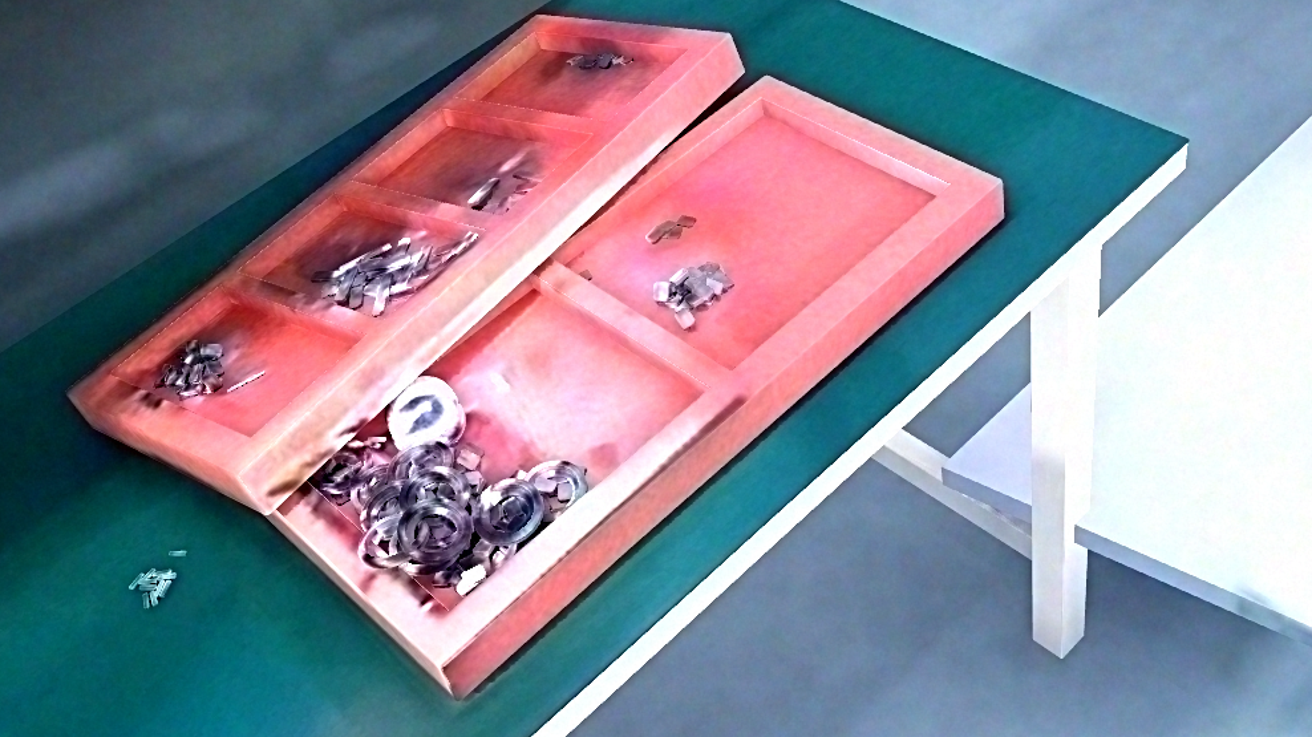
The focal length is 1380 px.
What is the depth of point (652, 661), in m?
1.574
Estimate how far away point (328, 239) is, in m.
1.001
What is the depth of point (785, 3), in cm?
115.6
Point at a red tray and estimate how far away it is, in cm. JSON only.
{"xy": [286, 442], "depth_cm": 81.0}
